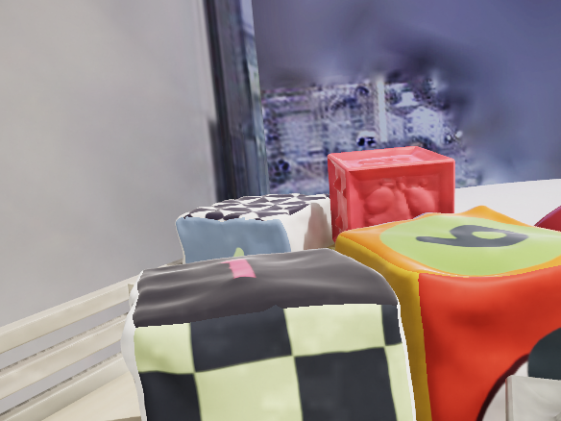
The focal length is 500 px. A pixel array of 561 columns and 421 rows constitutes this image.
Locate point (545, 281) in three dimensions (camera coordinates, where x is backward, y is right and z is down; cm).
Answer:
(-15.7, 8.1, 2.2)

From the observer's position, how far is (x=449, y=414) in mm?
155

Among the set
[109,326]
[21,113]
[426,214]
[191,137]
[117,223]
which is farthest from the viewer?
[191,137]

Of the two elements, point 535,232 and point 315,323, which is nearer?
point 315,323

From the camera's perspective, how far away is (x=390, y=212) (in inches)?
9.92

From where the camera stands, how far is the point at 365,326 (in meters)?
0.133

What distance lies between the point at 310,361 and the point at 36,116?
614mm

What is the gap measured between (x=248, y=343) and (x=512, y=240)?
110 mm

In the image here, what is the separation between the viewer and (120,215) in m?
0.793

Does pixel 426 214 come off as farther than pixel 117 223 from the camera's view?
No

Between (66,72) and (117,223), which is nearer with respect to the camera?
(66,72)

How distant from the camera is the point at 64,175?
0.672m

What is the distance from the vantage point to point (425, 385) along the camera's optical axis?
0.515ft

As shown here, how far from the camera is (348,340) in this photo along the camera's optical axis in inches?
5.20

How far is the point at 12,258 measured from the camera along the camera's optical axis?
57.8cm

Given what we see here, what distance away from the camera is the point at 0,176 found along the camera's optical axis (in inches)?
22.31

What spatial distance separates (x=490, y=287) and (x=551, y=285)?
2.1 centimetres

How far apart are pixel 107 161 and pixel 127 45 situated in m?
0.216

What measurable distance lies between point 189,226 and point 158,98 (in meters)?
0.692

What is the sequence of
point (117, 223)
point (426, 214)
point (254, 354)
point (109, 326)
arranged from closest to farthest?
point (254, 354) < point (426, 214) < point (109, 326) < point (117, 223)

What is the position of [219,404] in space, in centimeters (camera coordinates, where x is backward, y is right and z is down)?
(-12.6, -1.6, 4.9)

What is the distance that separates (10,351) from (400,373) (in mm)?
571

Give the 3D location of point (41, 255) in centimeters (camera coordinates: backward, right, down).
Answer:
(-62.4, -30.8, 5.8)
